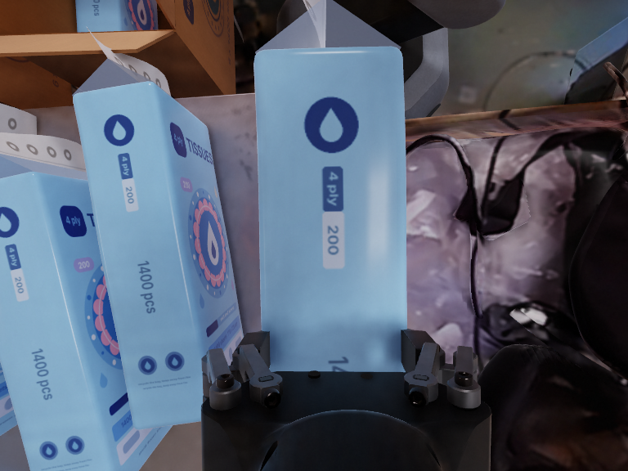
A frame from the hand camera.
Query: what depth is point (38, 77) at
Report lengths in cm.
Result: Its depth is about 73.6cm.
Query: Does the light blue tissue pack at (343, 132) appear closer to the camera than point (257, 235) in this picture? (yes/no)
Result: Yes.
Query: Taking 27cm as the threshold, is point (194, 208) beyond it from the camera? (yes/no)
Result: Yes.
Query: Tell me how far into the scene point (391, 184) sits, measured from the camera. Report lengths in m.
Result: Its depth is about 0.194m.
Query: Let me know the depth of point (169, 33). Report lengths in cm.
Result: Roughly 47.4cm from the viewpoint.
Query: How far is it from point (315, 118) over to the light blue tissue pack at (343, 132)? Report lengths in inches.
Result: About 0.7in.
